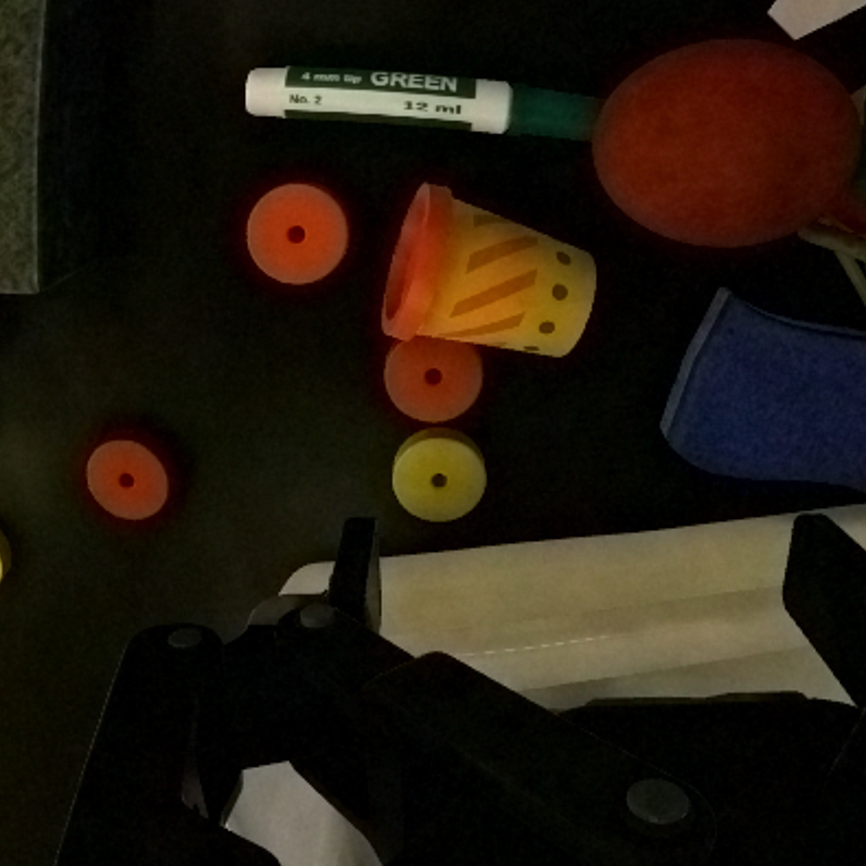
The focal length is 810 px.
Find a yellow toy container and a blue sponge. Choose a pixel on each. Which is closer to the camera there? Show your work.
Yellow toy container: at (474, 301), depth ≈ 23.6 cm
Blue sponge: at (744, 404), depth ≈ 28.0 cm
Depths: 23.6 < 28.0
Answer: yellow toy container
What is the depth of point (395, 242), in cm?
27.0
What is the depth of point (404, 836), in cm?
9.6
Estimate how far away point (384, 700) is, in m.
0.09
